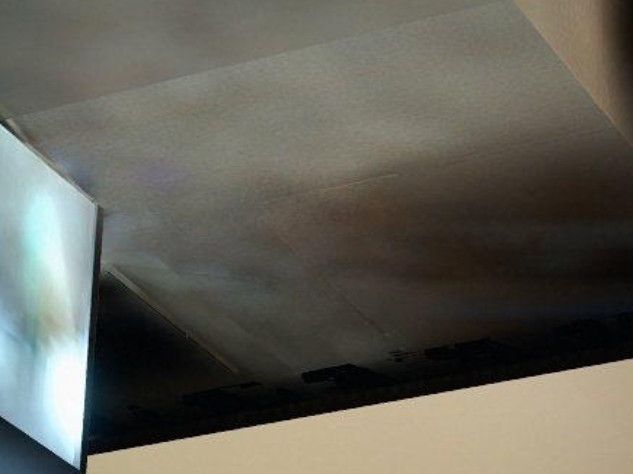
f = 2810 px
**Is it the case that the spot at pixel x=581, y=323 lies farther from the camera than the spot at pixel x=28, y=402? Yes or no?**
yes

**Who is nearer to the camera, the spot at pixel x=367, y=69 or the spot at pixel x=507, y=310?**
spot at pixel x=367, y=69

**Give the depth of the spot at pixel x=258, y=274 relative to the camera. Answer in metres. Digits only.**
4.45

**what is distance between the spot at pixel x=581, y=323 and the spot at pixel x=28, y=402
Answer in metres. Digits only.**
1.04

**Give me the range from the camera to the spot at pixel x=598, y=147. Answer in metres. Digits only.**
4.06

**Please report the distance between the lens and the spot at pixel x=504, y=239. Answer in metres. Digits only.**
4.32

